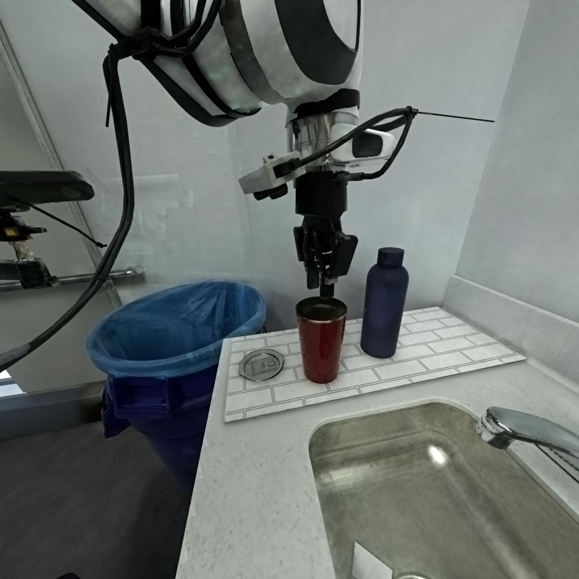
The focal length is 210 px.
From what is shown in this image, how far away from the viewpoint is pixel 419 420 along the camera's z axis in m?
0.388

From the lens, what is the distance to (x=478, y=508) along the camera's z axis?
0.337 meters

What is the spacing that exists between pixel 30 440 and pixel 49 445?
14.7 cm

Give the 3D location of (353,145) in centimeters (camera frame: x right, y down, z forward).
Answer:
(6.9, -15.6, 23.0)

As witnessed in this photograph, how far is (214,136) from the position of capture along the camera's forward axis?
862mm

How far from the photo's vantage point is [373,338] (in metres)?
0.426

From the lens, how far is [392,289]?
372mm

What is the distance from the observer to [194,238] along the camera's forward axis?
1003mm

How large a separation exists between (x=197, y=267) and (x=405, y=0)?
3.490 feet

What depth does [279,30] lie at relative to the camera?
0.471 ft

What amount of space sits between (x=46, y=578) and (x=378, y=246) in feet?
5.398

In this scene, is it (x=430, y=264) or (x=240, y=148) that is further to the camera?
(x=240, y=148)

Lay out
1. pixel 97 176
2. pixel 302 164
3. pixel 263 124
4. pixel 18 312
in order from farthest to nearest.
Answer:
1. pixel 18 312
2. pixel 97 176
3. pixel 263 124
4. pixel 302 164

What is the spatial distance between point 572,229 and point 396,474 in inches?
20.32

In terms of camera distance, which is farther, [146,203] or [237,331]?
[146,203]

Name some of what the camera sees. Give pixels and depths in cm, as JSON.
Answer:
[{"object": "dark blue bottle", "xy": [384, 332], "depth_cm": 41.0}, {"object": "tumbler", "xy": [324, 351], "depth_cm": 35.2}, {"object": "blue bin", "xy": [209, 314], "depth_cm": 103.4}, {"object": "tap", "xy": [498, 425], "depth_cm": 17.1}]

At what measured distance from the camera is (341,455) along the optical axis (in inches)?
15.50

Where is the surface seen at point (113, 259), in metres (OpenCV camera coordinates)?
(-0.172, -0.030, 0.208)
